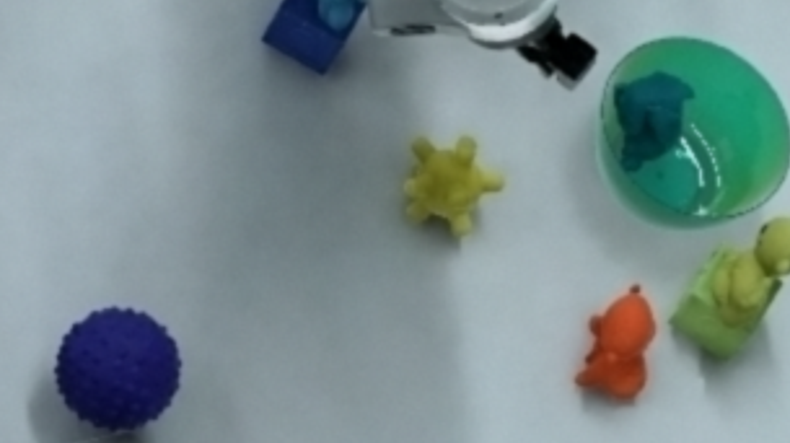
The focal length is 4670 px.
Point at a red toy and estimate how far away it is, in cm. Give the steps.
Pixel: (625, 322)
Edge pixels: (608, 390), (633, 285)
Size in pixels = √((633 - 608)² + (390 - 285)²) = 108 px
True size ≈ 8.2 cm
Distance = focal length × true size / size in pixels = 4670 × 8.2 / 108 = 354.6 cm
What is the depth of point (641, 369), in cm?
342.1
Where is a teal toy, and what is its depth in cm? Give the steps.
Pixel: (648, 115)
Edge pixels: (652, 75), (659, 157)
Size in pixels = √((659 - 652)² + (157 - 75)²) = 82 px
True size ≈ 6.2 cm
Distance = focal length × true size / size in pixels = 4670 × 6.2 / 82 = 353.1 cm
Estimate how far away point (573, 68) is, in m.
3.174
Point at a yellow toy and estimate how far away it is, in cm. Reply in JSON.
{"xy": [747, 268], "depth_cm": 341.5}
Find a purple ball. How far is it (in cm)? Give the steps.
Pixel: (138, 363)
Edge pixels: (57, 359), (178, 379)
Size in pixels = √((178 - 57)² + (379 - 359)²) = 123 px
True size ≈ 8.4 cm
Distance = focal length × true size / size in pixels = 4670 × 8.4 / 123 = 318.9 cm
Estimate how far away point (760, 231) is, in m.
3.418
